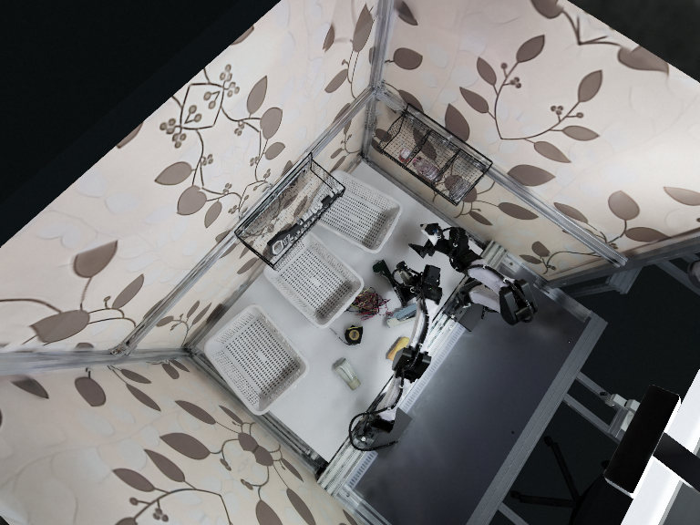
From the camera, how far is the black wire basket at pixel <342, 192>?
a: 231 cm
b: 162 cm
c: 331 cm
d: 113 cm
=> d
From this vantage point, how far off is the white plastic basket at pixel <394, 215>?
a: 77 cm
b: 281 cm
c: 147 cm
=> c
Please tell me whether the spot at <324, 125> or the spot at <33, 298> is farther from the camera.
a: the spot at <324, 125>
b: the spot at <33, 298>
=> a
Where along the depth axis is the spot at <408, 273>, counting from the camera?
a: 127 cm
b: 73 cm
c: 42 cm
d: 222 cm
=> a
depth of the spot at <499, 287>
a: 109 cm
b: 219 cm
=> a
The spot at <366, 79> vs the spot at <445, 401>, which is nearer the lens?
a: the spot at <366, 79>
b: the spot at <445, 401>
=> a
